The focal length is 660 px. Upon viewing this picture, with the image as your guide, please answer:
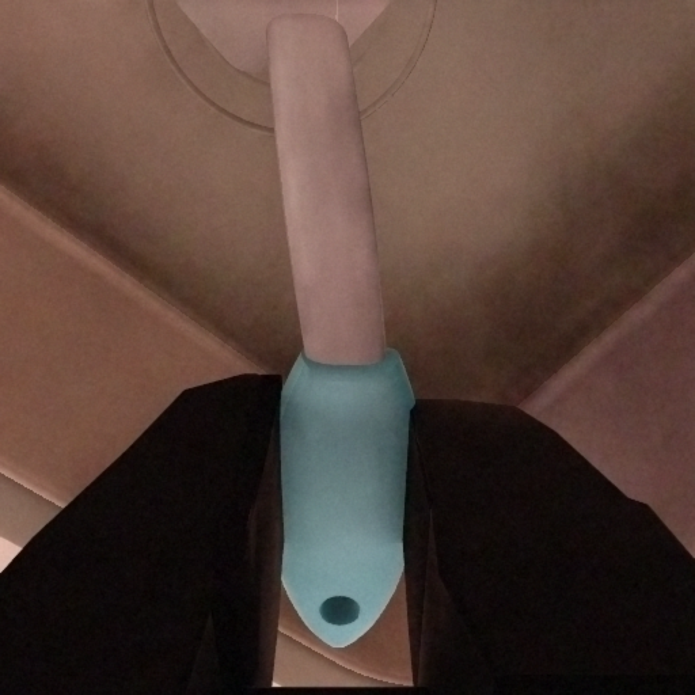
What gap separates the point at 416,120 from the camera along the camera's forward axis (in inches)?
5.51

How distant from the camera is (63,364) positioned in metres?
0.121

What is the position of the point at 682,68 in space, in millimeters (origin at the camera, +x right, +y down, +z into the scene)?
(70, -58, 137)

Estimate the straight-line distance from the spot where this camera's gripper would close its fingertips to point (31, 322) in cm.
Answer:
7.3

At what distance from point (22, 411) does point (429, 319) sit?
0.304 ft

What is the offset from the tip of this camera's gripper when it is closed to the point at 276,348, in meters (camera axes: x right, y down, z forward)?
(-0.017, -0.011, 0.082)

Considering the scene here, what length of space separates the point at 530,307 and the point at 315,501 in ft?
0.332

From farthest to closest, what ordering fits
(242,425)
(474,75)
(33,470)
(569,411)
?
(569,411) > (474,75) > (33,470) > (242,425)

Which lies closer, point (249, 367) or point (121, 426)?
point (121, 426)

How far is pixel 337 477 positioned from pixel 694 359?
9.7 cm

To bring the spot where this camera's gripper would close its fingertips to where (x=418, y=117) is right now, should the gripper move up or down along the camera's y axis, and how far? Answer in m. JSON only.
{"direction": "up", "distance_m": 0.060}

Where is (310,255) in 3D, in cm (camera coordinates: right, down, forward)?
(-0.4, -0.9, 6.5)

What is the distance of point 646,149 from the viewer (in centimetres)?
14.4

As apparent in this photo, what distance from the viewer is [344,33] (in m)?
0.060

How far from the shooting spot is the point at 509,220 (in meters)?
0.150

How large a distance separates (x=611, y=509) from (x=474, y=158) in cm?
11.0

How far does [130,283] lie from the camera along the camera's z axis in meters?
0.151

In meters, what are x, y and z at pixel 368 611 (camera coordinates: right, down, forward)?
(0.003, 0.034, 0.085)

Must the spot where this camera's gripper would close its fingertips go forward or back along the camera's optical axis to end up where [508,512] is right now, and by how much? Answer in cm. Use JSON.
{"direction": "back", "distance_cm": 3.4}

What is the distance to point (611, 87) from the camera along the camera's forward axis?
13.8 centimetres

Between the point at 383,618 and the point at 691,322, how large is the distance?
3.60 inches

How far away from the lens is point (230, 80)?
0.444ft

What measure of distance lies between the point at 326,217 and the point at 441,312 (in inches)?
3.92

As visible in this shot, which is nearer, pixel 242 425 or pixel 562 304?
pixel 242 425

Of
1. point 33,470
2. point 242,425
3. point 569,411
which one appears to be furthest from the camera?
point 569,411

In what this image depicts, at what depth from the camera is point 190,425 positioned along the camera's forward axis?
65 mm
